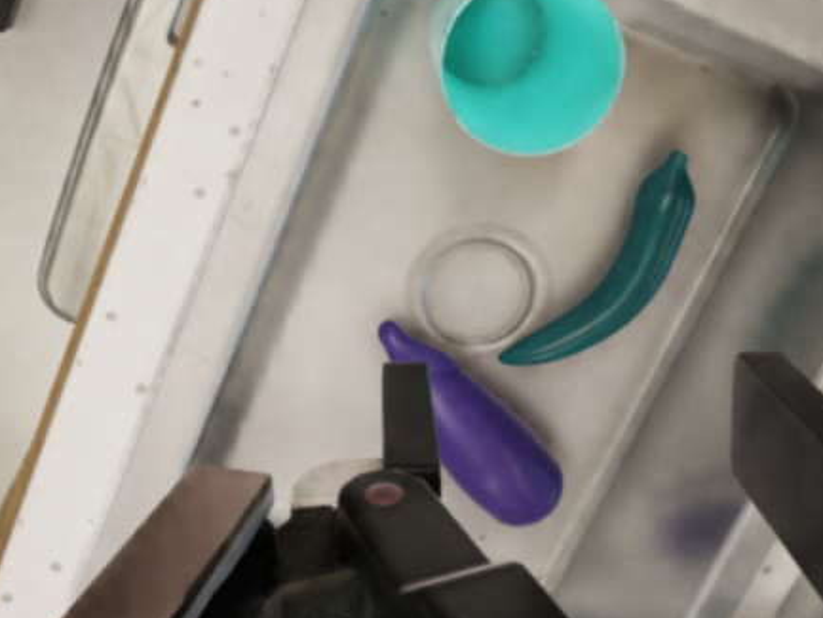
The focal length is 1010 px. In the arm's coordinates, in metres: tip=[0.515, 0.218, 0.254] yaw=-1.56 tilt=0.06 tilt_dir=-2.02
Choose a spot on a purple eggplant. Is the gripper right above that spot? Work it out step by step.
Purple eggplant: at (491, 480)
Where the gripper would land: (441, 138)
Error right in the image ≈ 0.012 m
Error up in the image ≈ -0.109 m
Image right, in the arm's axes = (cos(yaw), sin(yaw)) = (cos(-1.56), sin(-1.56)) = (0.011, -1.000)
Image up, in the arm's axes = (-sin(yaw), cos(yaw)) = (1.000, 0.011)
Move = error right · image right + error up · image up = 0.012 · (0.011, -1.000) + (-0.109) · (1.000, 0.011) = (-0.109, -0.013) m
Goal = tip + move = (0.515, 0.218) + (-0.109, -0.013) = (0.406, 0.205) m
Distance to move = √((-0.109)² + (-0.013)²) = 0.110 m
Lined up (within 0.02 m)? 0.110 ≥ 0.02, so no
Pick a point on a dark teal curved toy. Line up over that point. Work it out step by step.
Dark teal curved toy: at (633, 270)
Where the gripper would land: (441, 138)
Error right in the image ≈ 0.061 m
Error up in the image ≈ -0.044 m
Image right, in the arm's axes = (cos(yaw), sin(yaw)) = (cos(-1.56), sin(-1.56)) = (0.011, -1.000)
Image up, in the arm's axes = (-sin(yaw), cos(yaw)) = (1.000, 0.011)
Move = error right · image right + error up · image up = 0.061 · (0.011, -1.000) + (-0.044) · (1.000, 0.011) = (-0.043, -0.061) m
Goal = tip + move = (0.515, 0.218) + (-0.043, -0.061) = (0.472, 0.157) m
Distance to move = √((-0.043)² + (-0.061)²) = 0.075 m
Lined up before moving (within 0.02 m)? 0.075 ≥ 0.02, so no
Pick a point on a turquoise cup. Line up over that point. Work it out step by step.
Turquoise cup: at (554, 50)
Where the gripper would land: (441, 138)
Error right in the image ≈ 0.033 m
Error up in the image ≈ 0.030 m
Image right, in the arm's axes = (cos(yaw), sin(yaw)) = (cos(-1.56), sin(-1.56)) = (0.011, -1.000)
Image up, in the arm's axes = (-sin(yaw), cos(yaw)) = (1.000, 0.011)
Move = error right · image right + error up · image up = 0.033 · (0.011, -1.000) + 0.030 · (1.000, 0.011) = (0.030, -0.033) m
Goal = tip + move = (0.515, 0.218) + (0.030, -0.033) = (0.545, 0.185) m
Distance to move = √(0.030² + (-0.033)²) = 0.045 m
Lined up before moving (within 0.02 m)? 0.045 ≥ 0.02, so no
